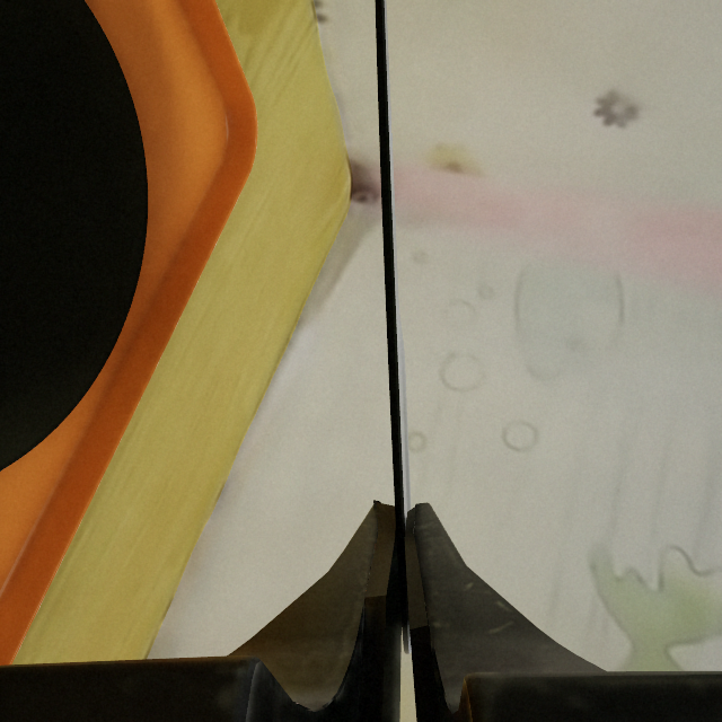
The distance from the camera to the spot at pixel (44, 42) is 232 mm.
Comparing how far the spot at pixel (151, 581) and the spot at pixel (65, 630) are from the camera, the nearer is the spot at pixel (65, 630).
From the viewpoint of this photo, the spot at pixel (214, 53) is 317 mm away.
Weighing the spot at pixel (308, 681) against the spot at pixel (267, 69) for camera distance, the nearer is the spot at pixel (308, 681).
